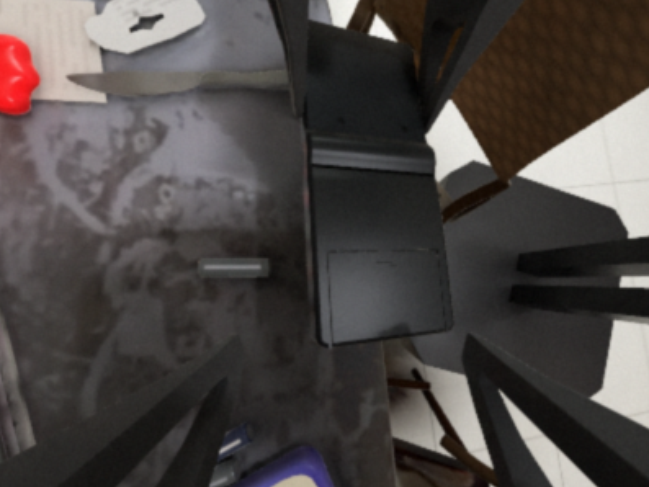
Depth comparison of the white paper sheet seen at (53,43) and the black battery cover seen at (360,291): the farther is the white paper sheet.
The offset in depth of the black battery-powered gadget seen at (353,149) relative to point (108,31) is -9.9 centimeters.
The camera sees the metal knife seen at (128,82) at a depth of 24.3 centimeters.
